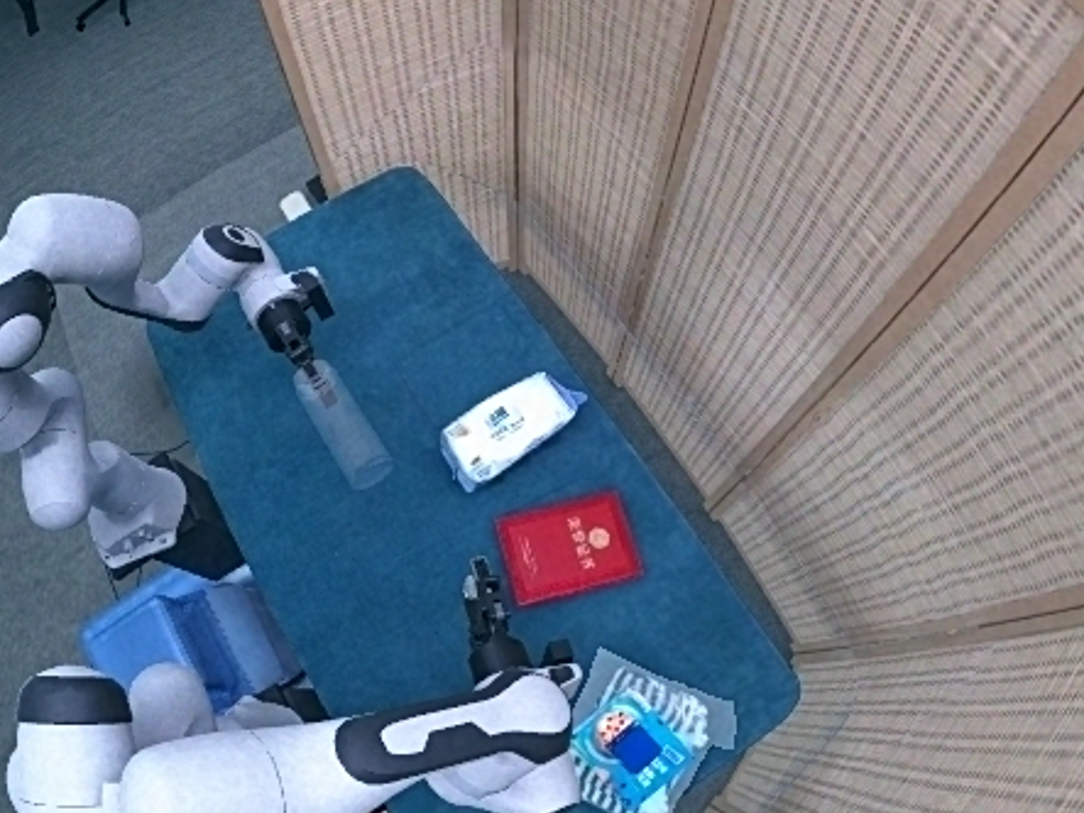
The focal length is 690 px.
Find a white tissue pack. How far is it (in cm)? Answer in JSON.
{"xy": [480, 432], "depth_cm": 113.9}
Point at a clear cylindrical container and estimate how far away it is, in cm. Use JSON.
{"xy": [336, 419], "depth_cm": 91.0}
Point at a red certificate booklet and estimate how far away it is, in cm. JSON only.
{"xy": [595, 552], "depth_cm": 116.9}
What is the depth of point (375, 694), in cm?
110.4
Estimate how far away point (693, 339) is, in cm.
148.2
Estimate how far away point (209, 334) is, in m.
1.298
